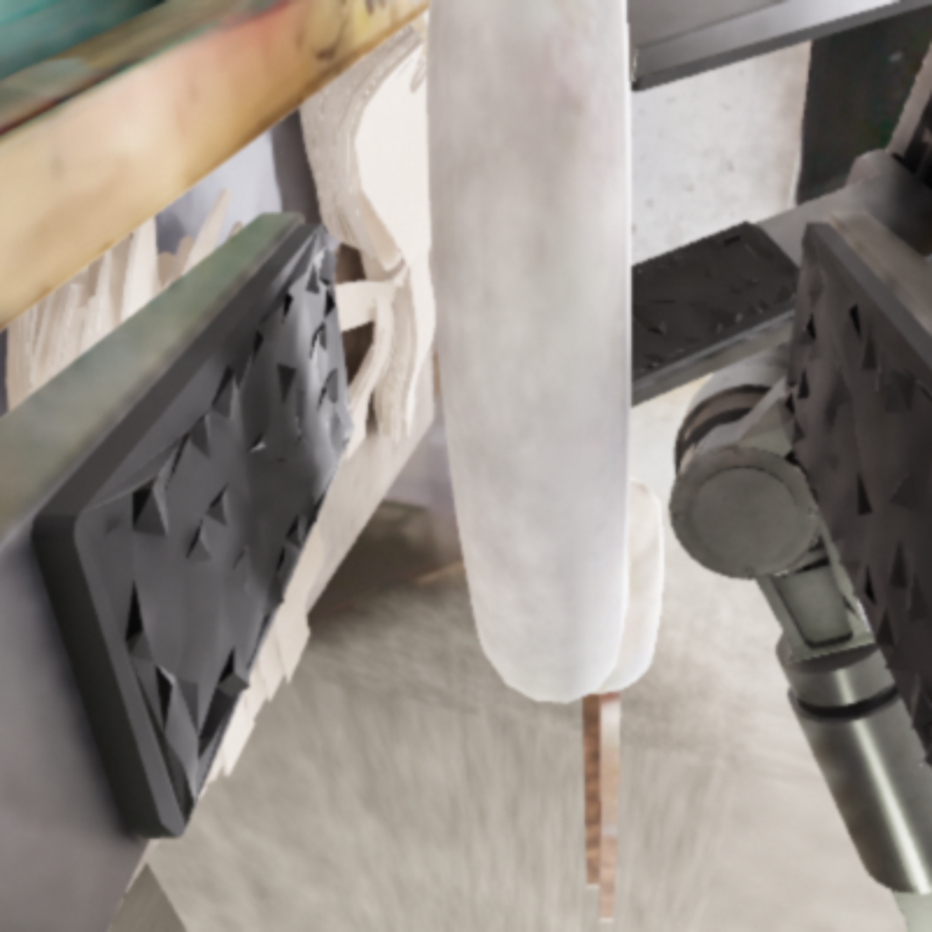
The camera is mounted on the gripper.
Which one is closer to the fingertips here, point (700, 33) or point (87, 311)?
=> Pretty sure it's point (700, 33).
How far to the left or right of where the gripper is pointing is point (693, 257), in centimetres?
=> Roughly 2.2 cm to the right.
how far do the fingers have to go forward to get to point (693, 257)
(in centimetres)
=> 7.5 cm forward.
